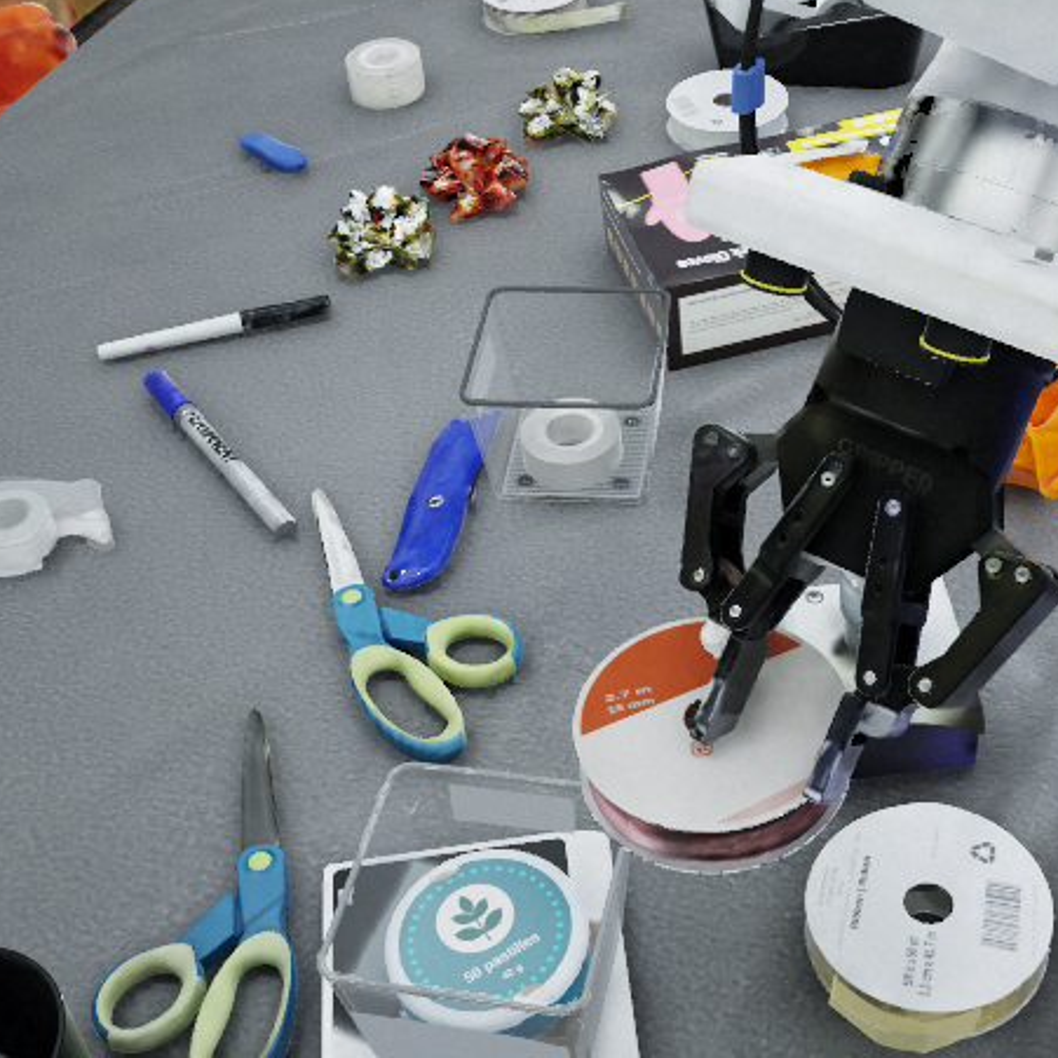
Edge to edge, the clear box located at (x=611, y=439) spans 4.0 in.
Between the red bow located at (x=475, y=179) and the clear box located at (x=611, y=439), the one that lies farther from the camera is the red bow.
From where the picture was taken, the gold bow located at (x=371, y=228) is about 43.3 in away.
